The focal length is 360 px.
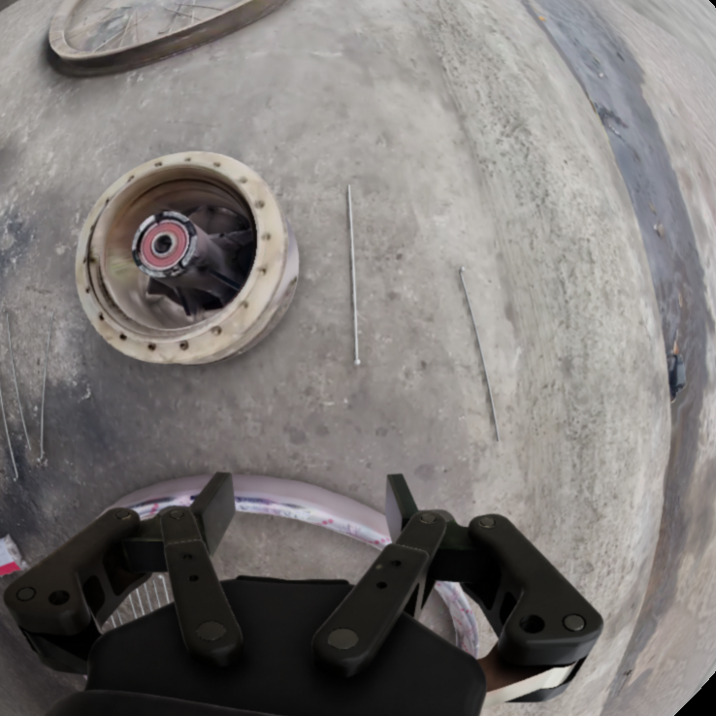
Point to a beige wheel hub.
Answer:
(207, 244)

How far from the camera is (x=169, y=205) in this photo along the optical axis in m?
0.244

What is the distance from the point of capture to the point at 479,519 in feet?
0.335

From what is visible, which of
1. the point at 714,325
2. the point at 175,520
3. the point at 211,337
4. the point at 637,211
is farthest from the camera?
the point at 714,325

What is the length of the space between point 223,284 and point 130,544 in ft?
0.716

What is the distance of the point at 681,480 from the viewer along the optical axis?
368 millimetres

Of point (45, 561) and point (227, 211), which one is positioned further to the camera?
point (227, 211)

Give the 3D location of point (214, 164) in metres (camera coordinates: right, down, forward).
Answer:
(-0.098, -0.136, 0.210)

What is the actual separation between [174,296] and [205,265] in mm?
66

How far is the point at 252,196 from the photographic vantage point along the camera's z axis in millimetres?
212

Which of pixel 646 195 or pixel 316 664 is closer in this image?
pixel 316 664

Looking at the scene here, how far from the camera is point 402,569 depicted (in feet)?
0.246

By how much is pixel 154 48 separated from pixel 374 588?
52.4cm

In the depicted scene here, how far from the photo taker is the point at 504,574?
8.0 centimetres

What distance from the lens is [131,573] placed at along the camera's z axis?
3.55 inches

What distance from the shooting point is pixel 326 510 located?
254 millimetres

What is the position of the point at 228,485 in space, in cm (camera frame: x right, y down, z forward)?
(-5.4, 5.5, 13.9)

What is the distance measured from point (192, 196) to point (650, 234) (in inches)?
22.12
